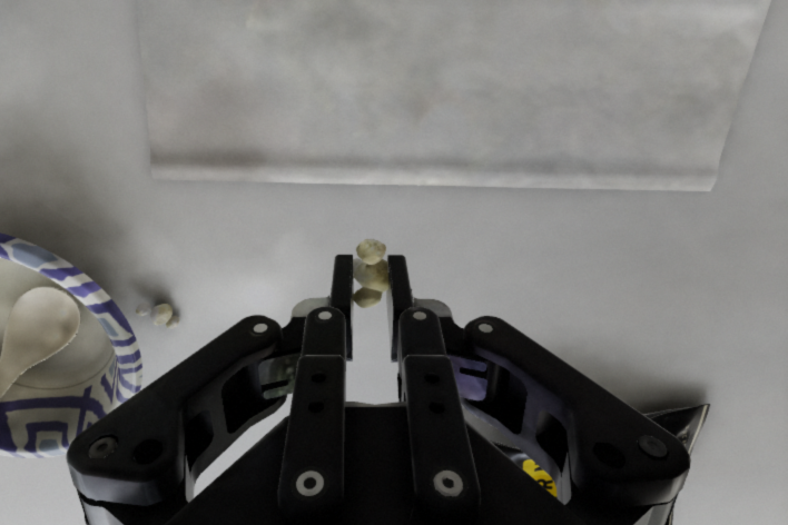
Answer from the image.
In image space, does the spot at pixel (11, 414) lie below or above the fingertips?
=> below
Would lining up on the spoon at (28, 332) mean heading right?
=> no
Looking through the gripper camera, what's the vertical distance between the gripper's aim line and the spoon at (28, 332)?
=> 79 mm down
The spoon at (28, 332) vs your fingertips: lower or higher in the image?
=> lower
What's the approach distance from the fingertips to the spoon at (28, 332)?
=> about 65 mm
